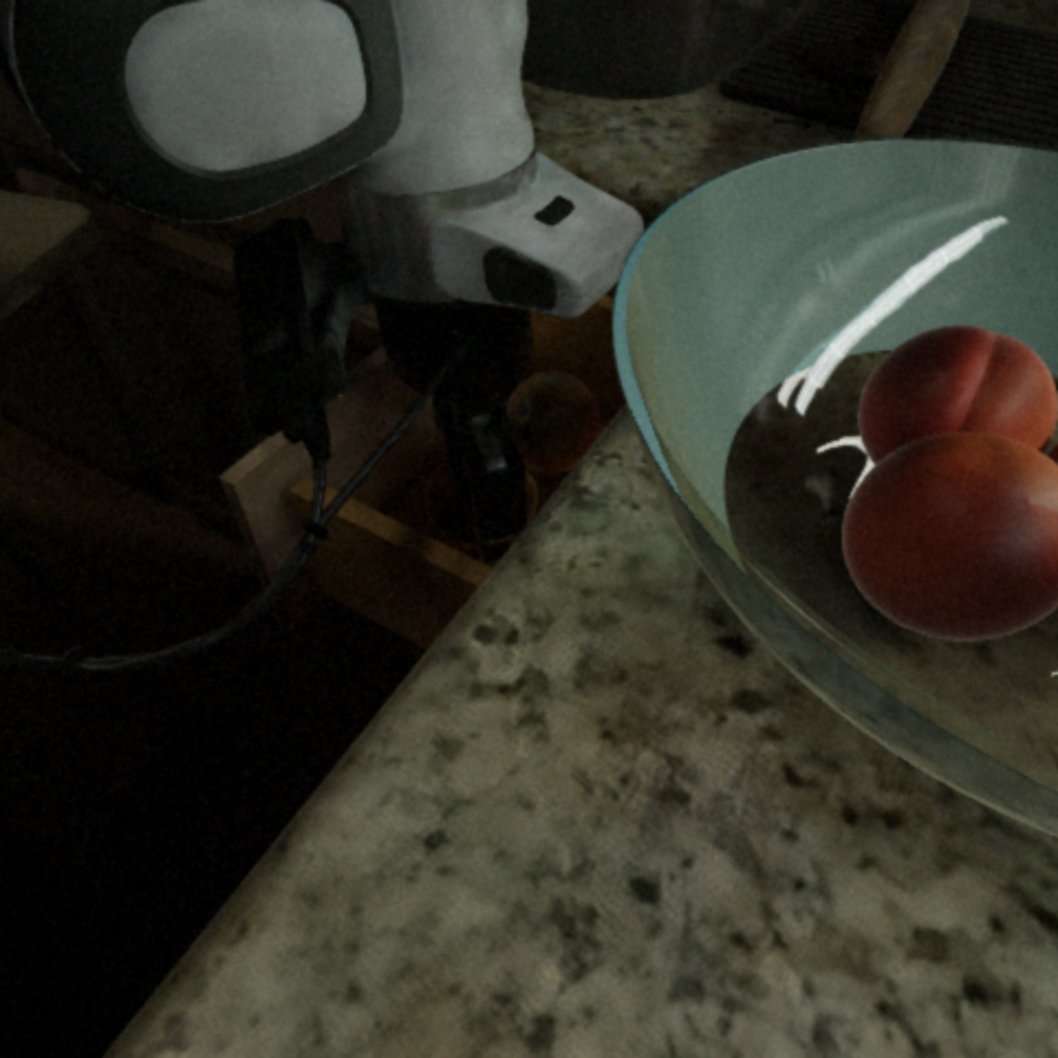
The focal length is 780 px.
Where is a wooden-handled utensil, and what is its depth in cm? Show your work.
Location: (931, 51)
Opposite edges: (888, 57), (936, 81)
Span in the image = √((936 − 888)² + (81 − 57)²) = 54 px
Actual span ≈ 3.6 cm
Depth = focal length × actual span / span in the image = 780 × 3.6 / 54 = 52.0 cm
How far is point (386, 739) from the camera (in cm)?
24.3
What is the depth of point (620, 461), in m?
0.33
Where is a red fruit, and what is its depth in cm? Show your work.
Location: (929, 569)
Opposite edges: (964, 432), (964, 641)
Span in the image = 641 − 432 = 209 px
Actual span ≈ 6.4 cm
Depth = focal length × actual span / span in the image = 780 × 6.4 / 209 = 23.9 cm
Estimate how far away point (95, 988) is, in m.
0.98
